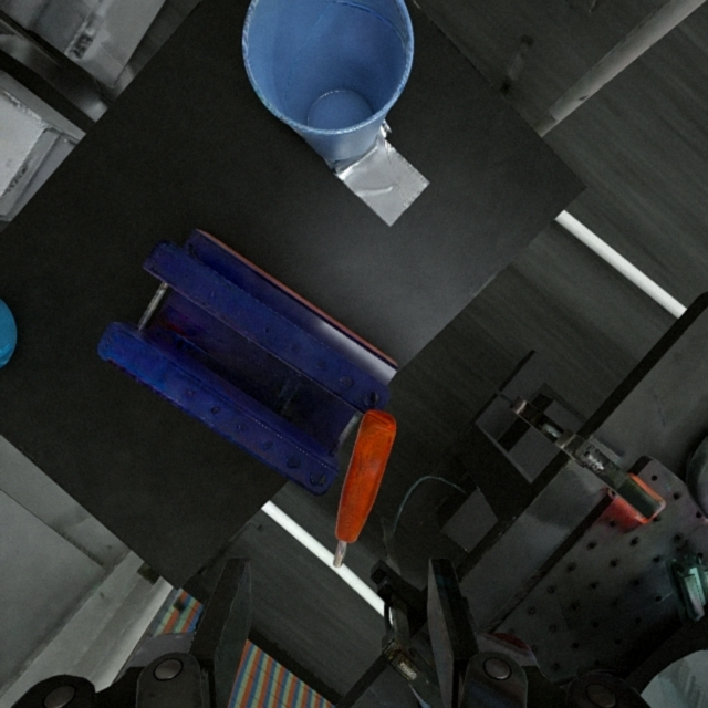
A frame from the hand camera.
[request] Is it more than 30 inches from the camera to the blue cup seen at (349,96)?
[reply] no
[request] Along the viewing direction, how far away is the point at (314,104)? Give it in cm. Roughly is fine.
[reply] 39 centimeters
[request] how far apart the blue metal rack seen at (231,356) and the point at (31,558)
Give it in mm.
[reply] 1323 millimeters
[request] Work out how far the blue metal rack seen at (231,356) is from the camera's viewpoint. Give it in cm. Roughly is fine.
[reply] 42 centimeters
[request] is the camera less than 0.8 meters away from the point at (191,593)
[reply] no
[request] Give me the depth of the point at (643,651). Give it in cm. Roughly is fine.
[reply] 43 centimeters
